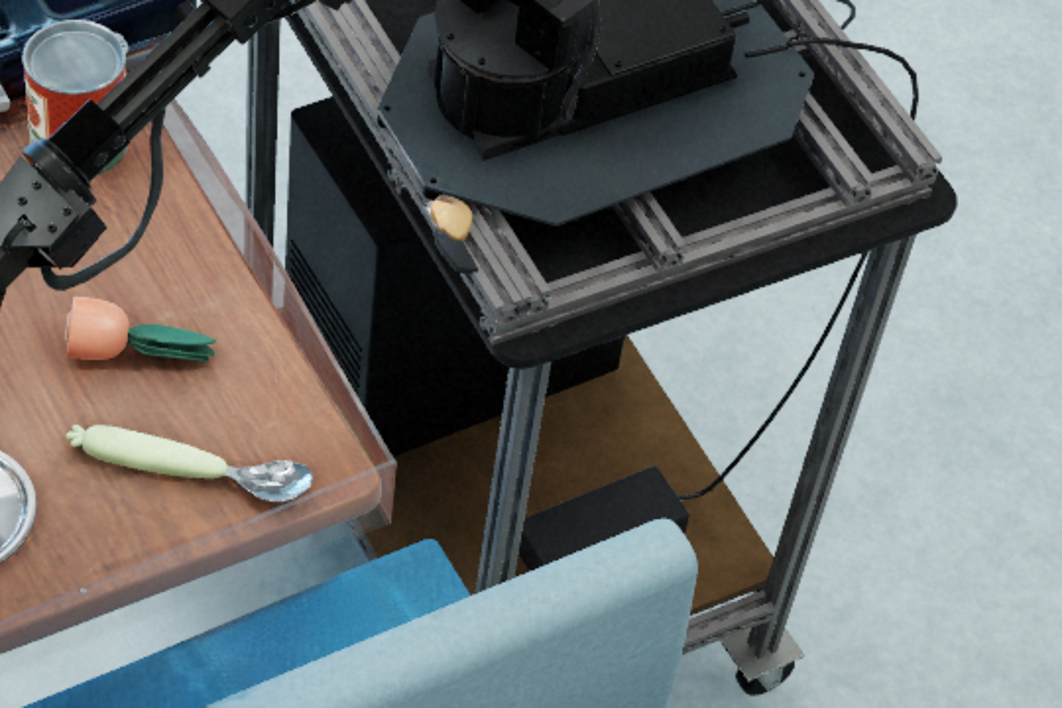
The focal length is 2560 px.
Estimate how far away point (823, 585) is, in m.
2.371
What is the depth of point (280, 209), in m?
2.607
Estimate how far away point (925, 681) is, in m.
2.314
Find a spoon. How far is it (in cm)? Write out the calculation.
Pixel: (124, 451)
Opposite edges: (70, 440), (310, 487)
Apparent span = sqrt((310 - 70)^2 + (487 - 440)^2) = 245 px
Physical span: about 14.9 cm
Distance = focal length * physical span / apparent span = 2560 * 14.9 / 245 = 155.7 cm
